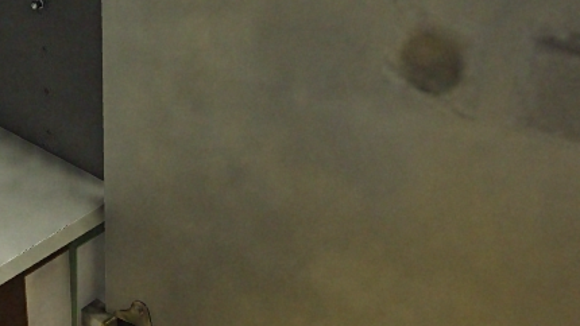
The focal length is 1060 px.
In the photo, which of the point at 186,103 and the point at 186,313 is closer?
the point at 186,103

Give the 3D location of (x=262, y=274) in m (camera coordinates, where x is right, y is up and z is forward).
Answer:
(-0.016, -0.066, 0.628)

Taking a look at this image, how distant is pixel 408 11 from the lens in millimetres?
502

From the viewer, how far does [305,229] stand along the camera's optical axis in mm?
595

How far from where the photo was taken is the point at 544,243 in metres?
0.520

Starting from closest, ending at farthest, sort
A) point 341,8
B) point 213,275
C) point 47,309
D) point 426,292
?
point 341,8 → point 426,292 → point 213,275 → point 47,309

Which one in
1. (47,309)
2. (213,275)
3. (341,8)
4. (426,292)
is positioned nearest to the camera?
(341,8)

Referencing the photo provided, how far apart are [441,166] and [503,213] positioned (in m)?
0.038

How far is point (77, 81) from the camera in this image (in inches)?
26.67

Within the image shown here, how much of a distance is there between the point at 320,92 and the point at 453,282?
123mm

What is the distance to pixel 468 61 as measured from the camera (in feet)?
1.632

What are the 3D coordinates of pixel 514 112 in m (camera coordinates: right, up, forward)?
(0.105, 0.024, 0.497)

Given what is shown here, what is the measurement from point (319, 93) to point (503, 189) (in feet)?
0.349

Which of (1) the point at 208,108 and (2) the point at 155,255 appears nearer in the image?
(1) the point at 208,108

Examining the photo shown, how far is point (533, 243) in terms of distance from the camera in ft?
1.718

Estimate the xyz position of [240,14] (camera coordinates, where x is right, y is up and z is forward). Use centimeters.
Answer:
(-2.6, 7.7, 55.2)

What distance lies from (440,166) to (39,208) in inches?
10.80

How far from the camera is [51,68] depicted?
2.256 ft

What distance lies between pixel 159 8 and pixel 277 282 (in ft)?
0.571

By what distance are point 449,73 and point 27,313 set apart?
332mm

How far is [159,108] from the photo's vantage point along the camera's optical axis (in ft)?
2.002

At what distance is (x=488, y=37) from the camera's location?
19.17 inches

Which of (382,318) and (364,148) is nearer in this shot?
(364,148)
